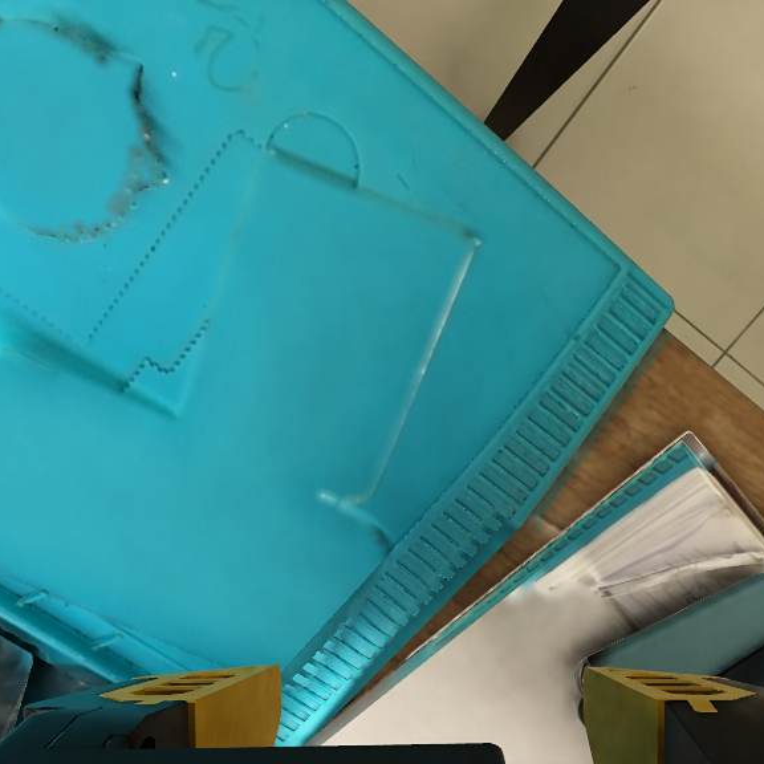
Is pixel [297, 185] or pixel [365, 616] nearer my end effector?
pixel [365, 616]
Robot, how far forward along the tool axis is pixel [496, 308] from your fingertips? Give it in metres. Number only.
0.049
To line the hand up with pixel [496, 308], how far left or right, and how far up or down? Give it in metres.
right by 0.021 / up by 0.106
